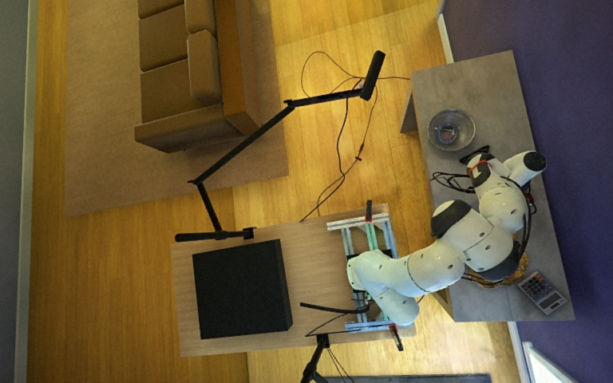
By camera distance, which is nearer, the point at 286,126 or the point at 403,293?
the point at 403,293

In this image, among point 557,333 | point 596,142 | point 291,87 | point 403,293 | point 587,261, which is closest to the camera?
point 403,293

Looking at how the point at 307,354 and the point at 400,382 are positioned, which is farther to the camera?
the point at 307,354

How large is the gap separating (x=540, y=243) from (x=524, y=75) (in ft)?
2.432

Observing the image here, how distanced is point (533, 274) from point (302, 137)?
5.585 ft

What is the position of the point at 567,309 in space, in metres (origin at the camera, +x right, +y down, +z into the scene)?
(1.053, 0.479, 1.074)

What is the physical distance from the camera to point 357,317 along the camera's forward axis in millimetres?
1240

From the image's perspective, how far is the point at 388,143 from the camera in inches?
81.54

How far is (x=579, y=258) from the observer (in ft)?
3.434

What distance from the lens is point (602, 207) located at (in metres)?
0.902

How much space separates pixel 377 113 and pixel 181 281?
180.3 cm

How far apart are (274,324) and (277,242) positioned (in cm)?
37.6

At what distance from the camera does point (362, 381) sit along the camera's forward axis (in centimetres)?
190.6

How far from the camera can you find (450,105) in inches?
50.29

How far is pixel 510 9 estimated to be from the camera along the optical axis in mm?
1206

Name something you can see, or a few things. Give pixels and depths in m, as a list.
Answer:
- calculator [538, 294]: 1.090 m
- silver bowl [462, 116]: 1.210 m

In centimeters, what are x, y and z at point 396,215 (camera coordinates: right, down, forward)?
(67.3, 17.7, 199.3)

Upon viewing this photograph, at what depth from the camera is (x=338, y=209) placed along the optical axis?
210.4 cm
